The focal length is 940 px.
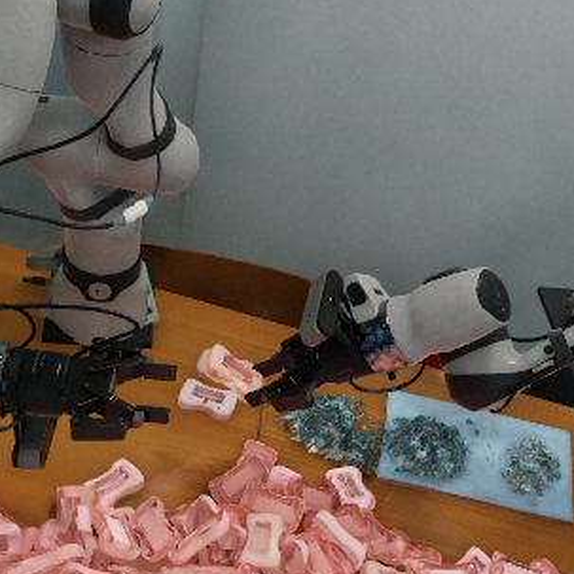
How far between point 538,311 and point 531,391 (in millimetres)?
528

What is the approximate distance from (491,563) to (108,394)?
592 millimetres

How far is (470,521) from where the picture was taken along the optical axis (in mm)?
1370

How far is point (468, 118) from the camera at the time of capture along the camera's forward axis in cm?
212.9

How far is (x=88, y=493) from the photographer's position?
4.161 ft

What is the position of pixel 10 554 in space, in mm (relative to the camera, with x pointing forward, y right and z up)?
(1143, -331, -321)

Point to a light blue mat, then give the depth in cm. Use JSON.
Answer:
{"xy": [499, 432], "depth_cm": 150.1}

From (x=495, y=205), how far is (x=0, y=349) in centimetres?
146.8

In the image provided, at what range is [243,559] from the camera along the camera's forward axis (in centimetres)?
117.8

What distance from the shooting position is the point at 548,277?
233.2 centimetres

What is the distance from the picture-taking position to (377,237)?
240.1 cm

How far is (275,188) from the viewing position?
239.4 centimetres

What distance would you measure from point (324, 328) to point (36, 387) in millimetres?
331

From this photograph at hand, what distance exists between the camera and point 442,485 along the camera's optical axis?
4.596 feet

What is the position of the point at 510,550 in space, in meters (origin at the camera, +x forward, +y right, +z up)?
(1.343, 0.326, -0.385)
